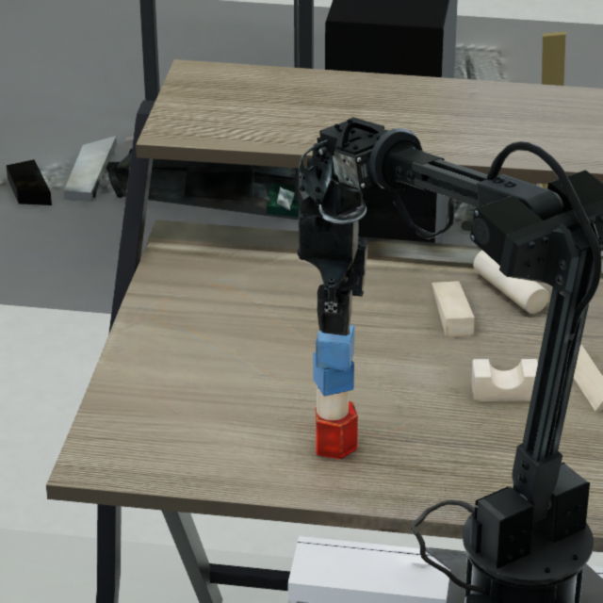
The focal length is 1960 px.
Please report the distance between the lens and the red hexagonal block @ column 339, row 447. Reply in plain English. Somewhere near 1.77 m.
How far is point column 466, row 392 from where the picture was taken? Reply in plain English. 1.86 m from the camera.
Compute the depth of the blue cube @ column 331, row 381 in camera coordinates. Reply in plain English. Approximately 1.73 m.
